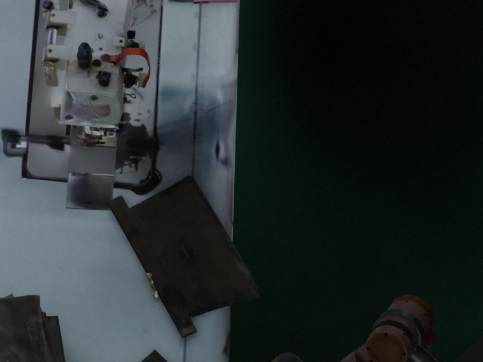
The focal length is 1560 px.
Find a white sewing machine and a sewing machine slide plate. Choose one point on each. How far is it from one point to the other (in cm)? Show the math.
White sewing machine: pixel (84, 81), depth ≈ 198.4 cm
Sewing machine slide plate: pixel (78, 192), depth ≈ 216.9 cm
Offset in the image plane ≈ 12.7 cm
Depth offset = 216.9 - 198.4 = 18.5 cm
Distance = sqrt(offset in the image plane^2 + depth offset^2) = sqrt(12.7^2 + 18.5^2) = 22.4 cm
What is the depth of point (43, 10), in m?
2.032
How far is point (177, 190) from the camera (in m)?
2.175
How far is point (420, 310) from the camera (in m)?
1.817
